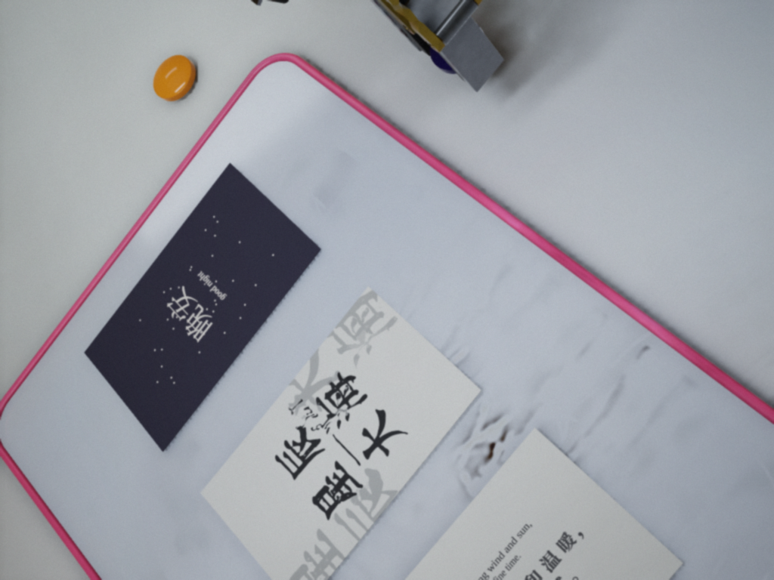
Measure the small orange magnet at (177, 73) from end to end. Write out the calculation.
Real size ≈ 3.0 cm
Opposite edges: (160, 96), (188, 59)
Size in the image = √((188 − 160)² + (96 − 59)²) = 46 px
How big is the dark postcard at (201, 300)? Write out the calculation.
Real size ≈ 14.3 cm
Opposite edges: (123, 401), (275, 205)
Size in the image = √((275 − 123)² + (401 − 205)²) = 248 px
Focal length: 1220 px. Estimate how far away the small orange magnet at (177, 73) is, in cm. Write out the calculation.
Distance = focal length × real size / size in the image = 1220 × 3.0 / 46 = 79.6 cm
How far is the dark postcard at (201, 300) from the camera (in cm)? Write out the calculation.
Distance = focal length × real size / size in the image = 1220 × 14.3 / 248 = 70.3 cm
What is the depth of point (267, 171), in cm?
70.5
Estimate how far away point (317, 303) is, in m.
0.660
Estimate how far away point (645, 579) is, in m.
0.530
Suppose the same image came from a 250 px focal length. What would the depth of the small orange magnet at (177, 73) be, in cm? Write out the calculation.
Distance = focal length × real size / size in the image = 250 × 3.0 / 46 = 16.3 cm
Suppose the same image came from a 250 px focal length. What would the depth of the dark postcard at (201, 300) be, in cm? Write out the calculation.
Distance = focal length × real size / size in the image = 250 × 14.3 / 248 = 14.4 cm
